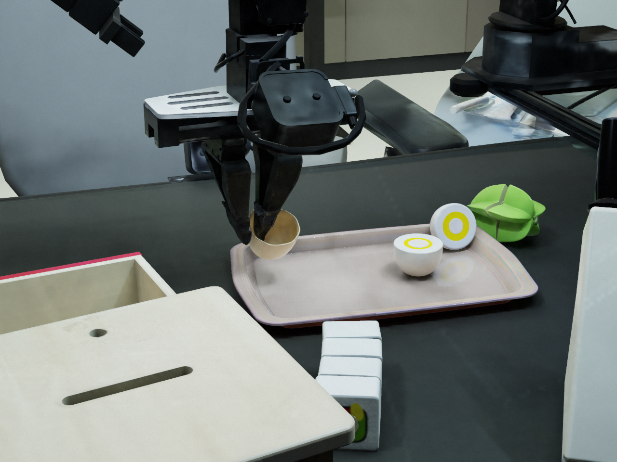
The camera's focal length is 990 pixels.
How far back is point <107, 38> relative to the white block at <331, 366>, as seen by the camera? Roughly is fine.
Around 57 centimetres.
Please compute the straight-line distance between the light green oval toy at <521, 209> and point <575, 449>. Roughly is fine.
Around 33 centimetres.
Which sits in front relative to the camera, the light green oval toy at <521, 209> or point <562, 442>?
Point <562, 442>.
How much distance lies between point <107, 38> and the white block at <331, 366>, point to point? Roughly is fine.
Around 70 centimetres.
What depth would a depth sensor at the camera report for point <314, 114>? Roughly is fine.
Around 61 centimetres.
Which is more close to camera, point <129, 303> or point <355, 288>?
Point <129, 303>.
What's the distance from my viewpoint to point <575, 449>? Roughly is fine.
Around 53 centimetres.
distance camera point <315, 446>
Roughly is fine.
Around 40 centimetres.
